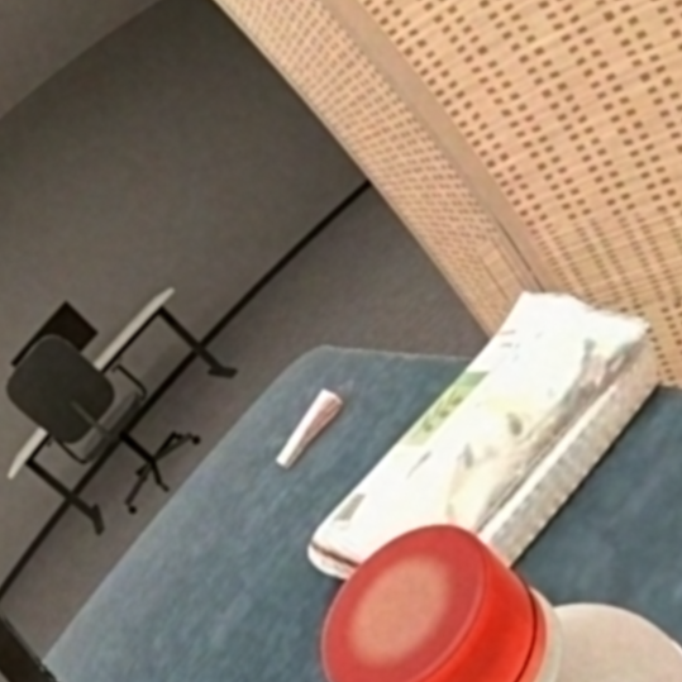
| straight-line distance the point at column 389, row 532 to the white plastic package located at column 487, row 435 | 7.0 cm |
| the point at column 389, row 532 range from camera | 29.3 cm |
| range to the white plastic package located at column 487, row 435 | 29.7 cm |
